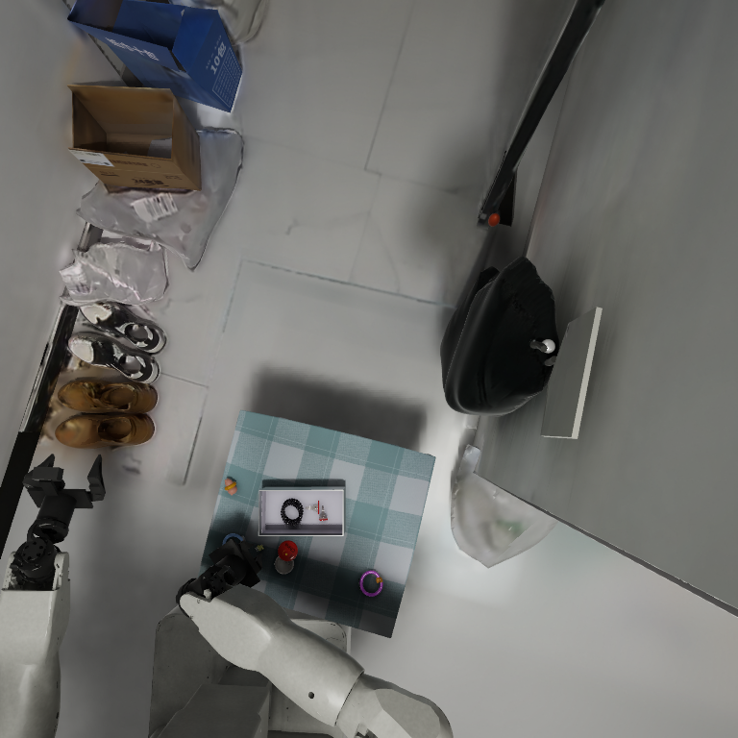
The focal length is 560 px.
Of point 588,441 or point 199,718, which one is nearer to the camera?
point 588,441

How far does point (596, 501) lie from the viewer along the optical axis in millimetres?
666

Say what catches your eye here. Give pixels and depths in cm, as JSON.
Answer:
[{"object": "translucent plastic bag", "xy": [110, 266], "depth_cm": 167.0}, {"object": "long black bar", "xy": [502, 182], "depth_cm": 145.7}, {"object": "grey open box", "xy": [277, 496], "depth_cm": 127.3}, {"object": "grey plastic bag", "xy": [117, 208], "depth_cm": 167.0}, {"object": "black bag", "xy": [476, 345], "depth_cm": 103.9}, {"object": "brown carton", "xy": [132, 113], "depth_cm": 158.4}]

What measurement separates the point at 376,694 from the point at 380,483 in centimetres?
47.7

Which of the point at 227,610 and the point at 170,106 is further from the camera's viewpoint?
the point at 170,106

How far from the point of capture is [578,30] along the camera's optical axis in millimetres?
910

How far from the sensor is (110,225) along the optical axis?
166.6 centimetres

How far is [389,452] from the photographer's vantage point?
1279 millimetres

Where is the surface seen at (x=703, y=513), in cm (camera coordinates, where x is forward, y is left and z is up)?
(44.9, -27.1, -11.7)

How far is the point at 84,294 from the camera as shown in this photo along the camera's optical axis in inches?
65.42

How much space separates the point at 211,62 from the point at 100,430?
1137 mm

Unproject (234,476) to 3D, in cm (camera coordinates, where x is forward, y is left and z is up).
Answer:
(128.3, 31.0, -24.8)

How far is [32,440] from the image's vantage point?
1722mm

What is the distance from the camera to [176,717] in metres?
1.146

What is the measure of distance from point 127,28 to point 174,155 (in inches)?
21.25

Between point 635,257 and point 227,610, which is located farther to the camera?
point 227,610

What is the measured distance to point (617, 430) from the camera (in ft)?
2.172

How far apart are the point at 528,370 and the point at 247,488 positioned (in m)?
0.697
